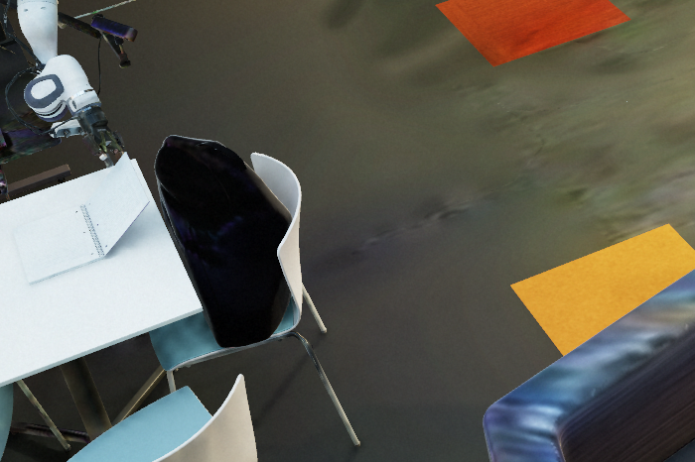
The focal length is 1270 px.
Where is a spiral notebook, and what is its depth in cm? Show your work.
Pixel: (57, 250)
Edge pixels: (23, 267), (142, 186)
Apparent span = √((142 - 23)² + (267 - 186)²) = 144 px
Real span ≈ 38.4 cm
Depth = focal length · real span / apparent span = 1270 · 38.4 / 144 = 338.7 cm
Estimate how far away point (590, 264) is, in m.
4.253
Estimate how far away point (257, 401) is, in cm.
395.9
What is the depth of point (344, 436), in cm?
380.0
